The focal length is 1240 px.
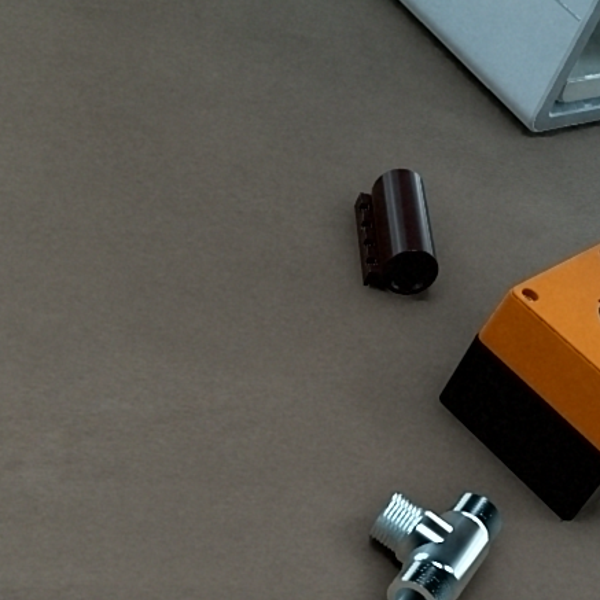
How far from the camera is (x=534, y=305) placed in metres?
0.50

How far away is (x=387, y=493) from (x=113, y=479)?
0.11 metres

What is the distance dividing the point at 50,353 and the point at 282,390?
96 mm

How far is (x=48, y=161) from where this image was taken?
0.57 m

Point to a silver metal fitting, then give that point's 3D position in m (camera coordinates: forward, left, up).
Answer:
(449, 559), at (0.446, -0.053, -0.093)

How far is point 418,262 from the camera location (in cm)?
59.4

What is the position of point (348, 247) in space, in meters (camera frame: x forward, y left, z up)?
(0.598, -0.023, 0.025)

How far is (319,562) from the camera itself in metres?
0.46

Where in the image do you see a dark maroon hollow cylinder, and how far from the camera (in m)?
[393, 214], 0.586 m

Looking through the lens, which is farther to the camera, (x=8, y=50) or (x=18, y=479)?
(x=8, y=50)

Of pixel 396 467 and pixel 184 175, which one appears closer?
pixel 396 467

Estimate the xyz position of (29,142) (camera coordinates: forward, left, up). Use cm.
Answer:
(57.7, 12.6, 7.4)

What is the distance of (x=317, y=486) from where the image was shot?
0.48 m

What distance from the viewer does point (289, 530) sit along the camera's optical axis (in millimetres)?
462

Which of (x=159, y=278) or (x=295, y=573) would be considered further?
(x=159, y=278)

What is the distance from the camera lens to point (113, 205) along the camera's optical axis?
22.20 inches

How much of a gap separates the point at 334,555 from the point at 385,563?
20 millimetres

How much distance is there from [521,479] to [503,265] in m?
0.14

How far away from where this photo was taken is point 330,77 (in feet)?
2.32
